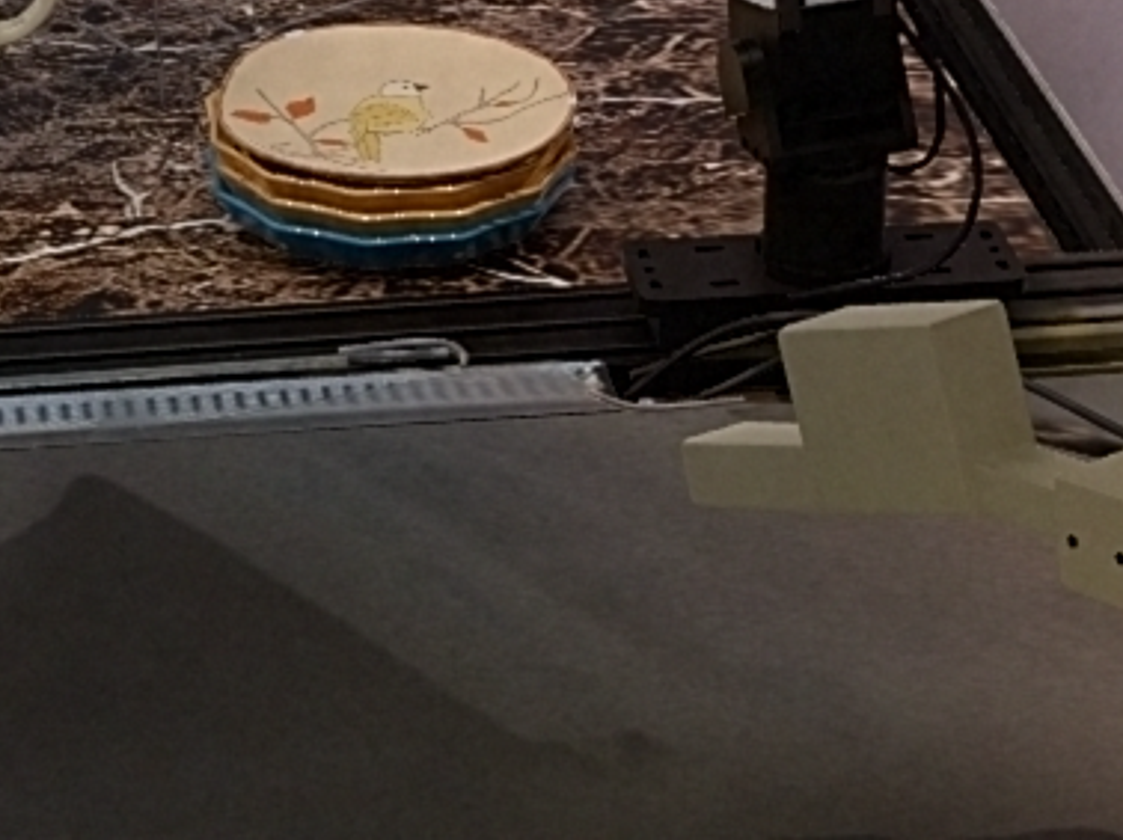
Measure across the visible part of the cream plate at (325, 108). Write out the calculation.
True span ≈ 19.3 cm
Edges: (216, 103), (576, 103)
Apparent span = 576 − 216 = 360 px
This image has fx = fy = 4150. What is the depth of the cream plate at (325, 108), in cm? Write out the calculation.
Distance = focal length × true span / apparent span = 4150 × 19.3 / 360 = 222.5 cm
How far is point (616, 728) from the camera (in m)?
1.795
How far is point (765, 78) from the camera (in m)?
2.083
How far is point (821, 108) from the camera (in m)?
2.089
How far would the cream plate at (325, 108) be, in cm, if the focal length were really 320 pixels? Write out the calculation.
Distance = focal length × true span / apparent span = 320 × 19.3 / 360 = 17.2 cm
